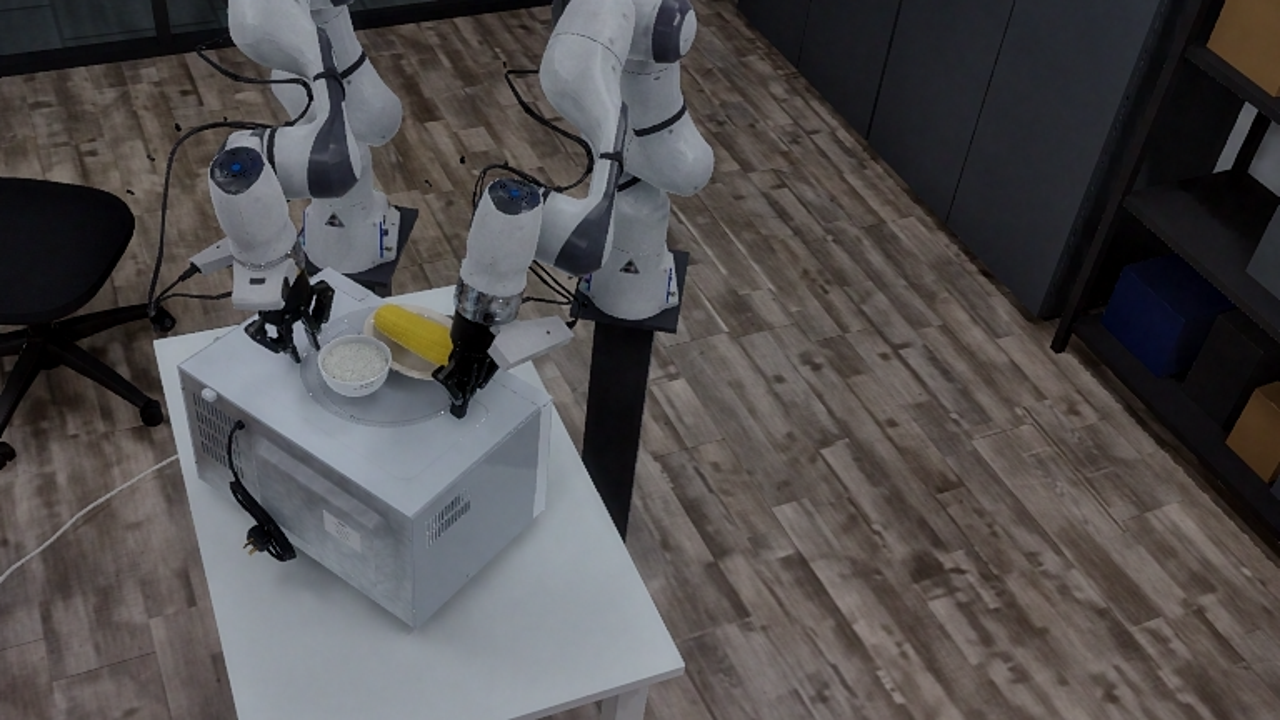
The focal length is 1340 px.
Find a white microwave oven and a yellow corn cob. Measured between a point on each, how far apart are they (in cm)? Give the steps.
White microwave oven: at (434, 517), depth ≈ 177.8 cm
Yellow corn cob: at (412, 332), depth ≈ 191.1 cm
Gap in the image plane ≈ 25.3 cm
Depth gap = 191.1 − 177.8 = 13.3 cm
Distance = √(gap in the image plane² + depth gap²) = √(25.3² + 13.3²) = 28.6 cm
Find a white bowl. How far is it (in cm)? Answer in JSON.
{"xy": [352, 339], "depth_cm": 189.0}
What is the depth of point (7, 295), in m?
2.82
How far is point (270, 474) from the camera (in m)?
1.87
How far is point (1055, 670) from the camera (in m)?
2.90
